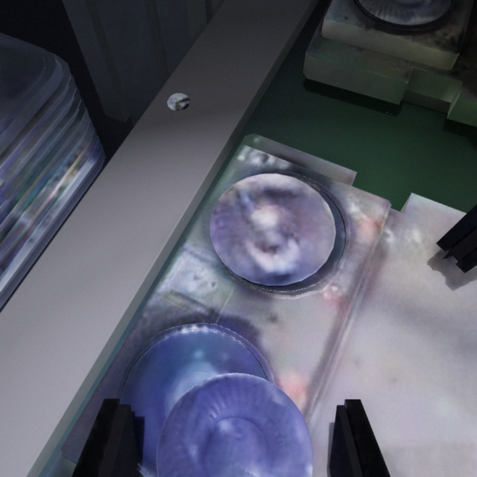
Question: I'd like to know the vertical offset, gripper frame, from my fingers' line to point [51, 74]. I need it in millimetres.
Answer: up by 70mm

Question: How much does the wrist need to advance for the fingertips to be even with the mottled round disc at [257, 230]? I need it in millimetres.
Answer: 58mm

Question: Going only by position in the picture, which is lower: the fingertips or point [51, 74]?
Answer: the fingertips

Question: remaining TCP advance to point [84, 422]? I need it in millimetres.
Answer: 10mm

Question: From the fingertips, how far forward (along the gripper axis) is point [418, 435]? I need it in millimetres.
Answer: 13mm

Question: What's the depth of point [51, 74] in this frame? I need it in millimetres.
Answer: 253mm

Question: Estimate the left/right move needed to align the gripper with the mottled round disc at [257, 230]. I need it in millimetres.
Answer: right by 8mm

